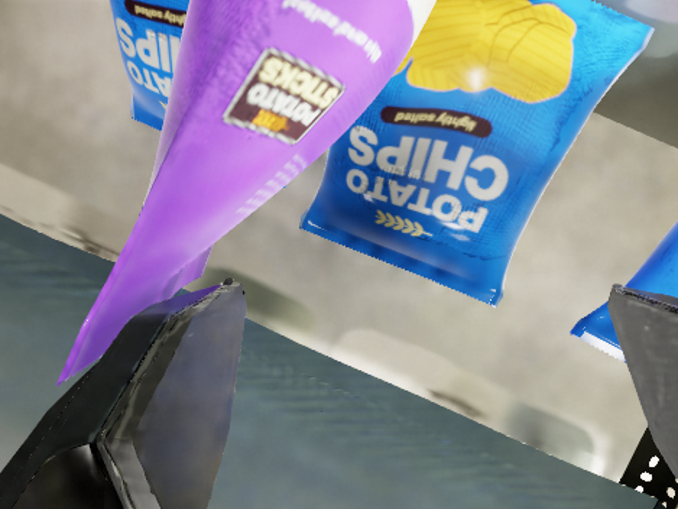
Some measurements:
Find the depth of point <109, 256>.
568 millimetres
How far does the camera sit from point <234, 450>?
327 millimetres
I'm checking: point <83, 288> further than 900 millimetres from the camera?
no
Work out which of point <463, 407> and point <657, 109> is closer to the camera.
point <657, 109>
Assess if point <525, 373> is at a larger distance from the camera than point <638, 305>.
yes
